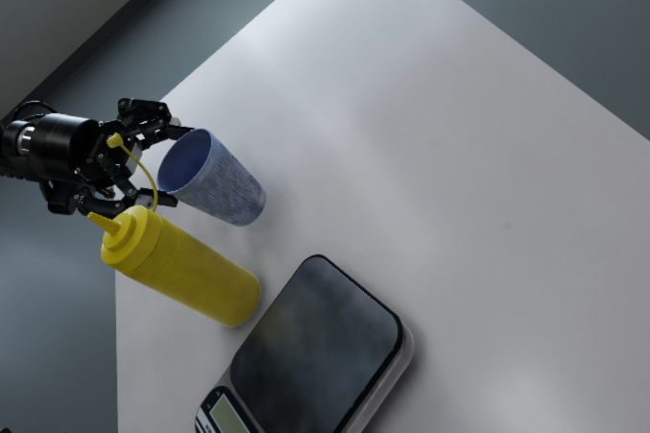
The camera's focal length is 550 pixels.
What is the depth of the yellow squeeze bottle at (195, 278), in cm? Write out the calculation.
Actual span ≈ 6.1 cm
Edge pixels: (181, 303), (214, 249)
Span in the image = √((214 - 181)² + (303 - 249)²) = 63 px
Depth = focal length · actual span / span in the image = 550 · 6.1 / 63 = 53.3 cm
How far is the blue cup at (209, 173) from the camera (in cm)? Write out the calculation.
Actual span ≈ 12.4 cm
Edge pixels: (168, 151), (265, 203)
Span in the image = √((265 - 168)² + (203 - 151)²) = 110 px
Depth = focal length · actual span / span in the image = 550 · 12.4 / 110 = 62.0 cm
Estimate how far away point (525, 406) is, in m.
0.38
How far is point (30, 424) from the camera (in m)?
1.96
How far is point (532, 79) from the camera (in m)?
0.54
